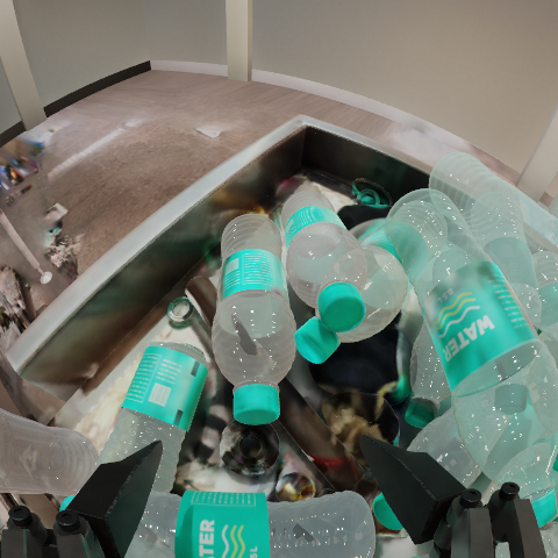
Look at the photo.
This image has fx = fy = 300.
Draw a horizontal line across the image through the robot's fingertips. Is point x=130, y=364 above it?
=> Yes.
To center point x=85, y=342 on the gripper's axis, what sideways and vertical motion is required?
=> Move the gripper 15.3 centimetres left and 1.7 centimetres up.
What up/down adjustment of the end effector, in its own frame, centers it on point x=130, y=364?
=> The up/down move of the end effector in its own frame that lines it up with point x=130, y=364 is 1.1 centimetres down.
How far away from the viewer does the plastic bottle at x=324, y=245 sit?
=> Close to 20.9 centimetres.
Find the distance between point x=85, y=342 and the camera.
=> Close to 24.1 centimetres.
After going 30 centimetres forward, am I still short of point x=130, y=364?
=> no
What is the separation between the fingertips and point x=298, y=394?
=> 12.5 centimetres in a straight line.
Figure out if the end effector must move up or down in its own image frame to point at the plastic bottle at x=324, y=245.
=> Should be up.
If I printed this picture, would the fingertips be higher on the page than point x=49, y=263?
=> No.
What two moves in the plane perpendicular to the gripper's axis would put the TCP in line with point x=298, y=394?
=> The sideways and vertical offset from the gripper's axis to point x=298, y=394 is 3.8 centimetres right and 2.3 centimetres down.
